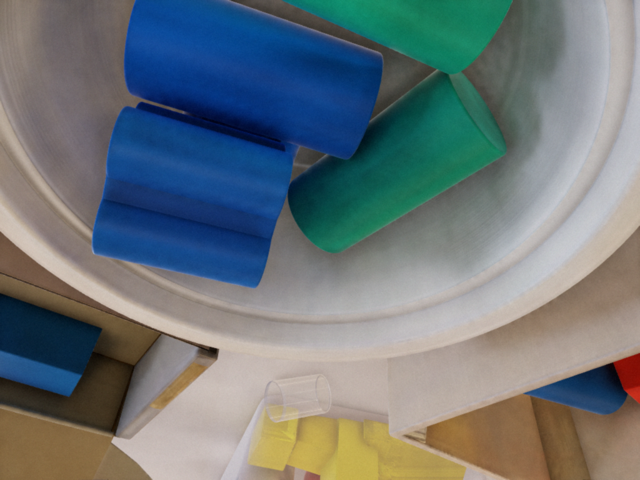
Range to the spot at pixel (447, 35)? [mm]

~101 mm.

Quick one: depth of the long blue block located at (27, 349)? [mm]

~237 mm.

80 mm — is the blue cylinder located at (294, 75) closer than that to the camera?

No.

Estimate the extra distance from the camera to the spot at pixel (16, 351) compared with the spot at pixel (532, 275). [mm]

~109 mm.

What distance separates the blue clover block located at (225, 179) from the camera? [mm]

~106 mm.

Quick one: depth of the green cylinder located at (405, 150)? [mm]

~126 mm.

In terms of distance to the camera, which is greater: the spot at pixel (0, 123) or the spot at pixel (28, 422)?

The spot at pixel (28, 422).

